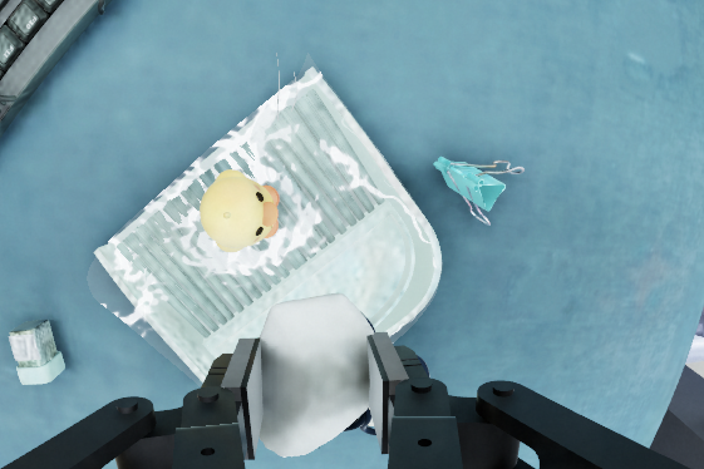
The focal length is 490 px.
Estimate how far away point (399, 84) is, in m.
0.237
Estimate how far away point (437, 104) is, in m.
0.240
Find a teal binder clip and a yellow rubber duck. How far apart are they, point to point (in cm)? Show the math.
Teal binder clip: at (463, 179), depth ≈ 21.9 cm
Yellow rubber duck: at (225, 206), depth ≈ 19.9 cm
Gap across the image ≈ 10.7 cm
Depth gap = 21.9 - 19.9 = 2.0 cm
Straight-line distance = sqrt(gap across the image^2 + depth gap^2) = sqrt(10.7^2 + 2.0^2) = 10.9 cm
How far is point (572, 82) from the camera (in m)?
0.239
